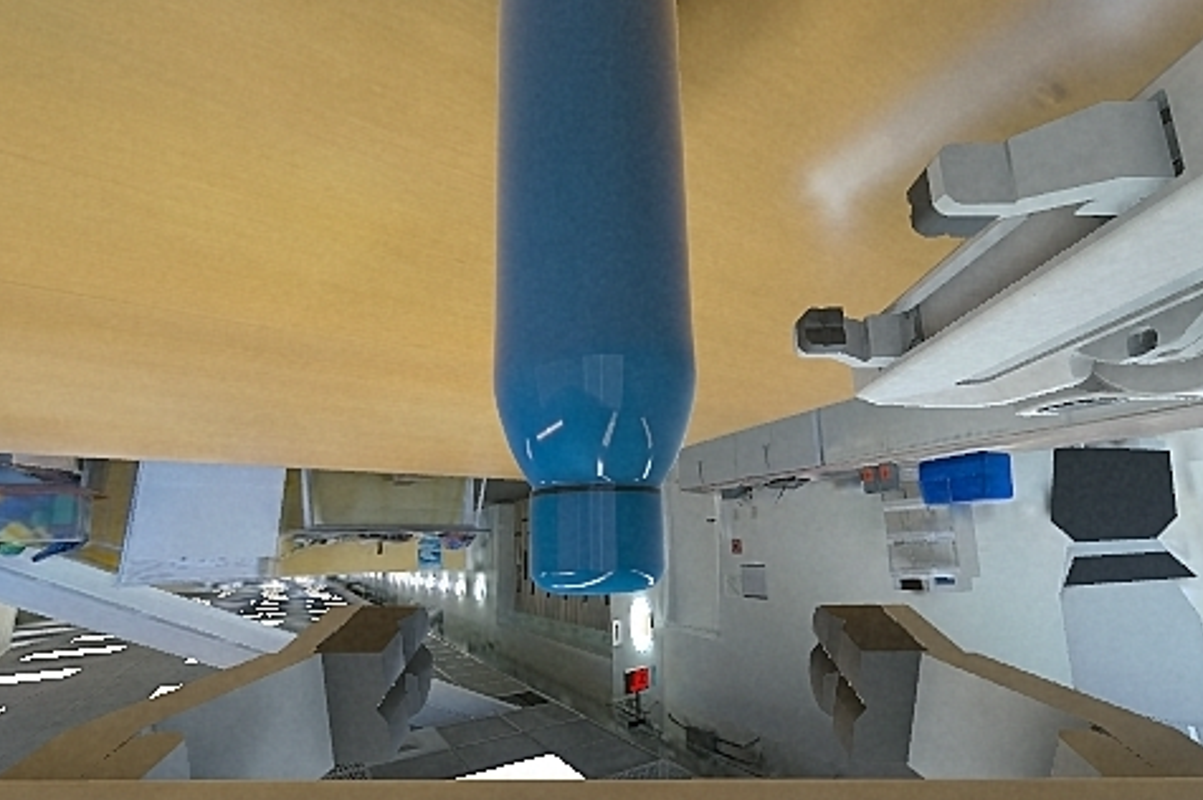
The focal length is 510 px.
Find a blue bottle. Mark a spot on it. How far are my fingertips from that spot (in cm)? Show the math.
Where the fingertips would meet: at (621, 642), depth: about 9.1 cm
Blue bottle: at (588, 289), depth: about 14.2 cm
Ahead = object depth - fingertip depth = 14.2 - 9.1 = 5.1 cm
Right of the fingertips: about -0.9 cm
Down from the fingertips: about -7.9 cm
Distance = sqrt(ahead^2 + right^2 + down^2) = sqrt(5.1^2 + (-0.9)^2 + (-7.9)^2) = 9.4 cm
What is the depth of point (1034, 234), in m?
0.166
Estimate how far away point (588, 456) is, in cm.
14.3
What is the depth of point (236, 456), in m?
1.135
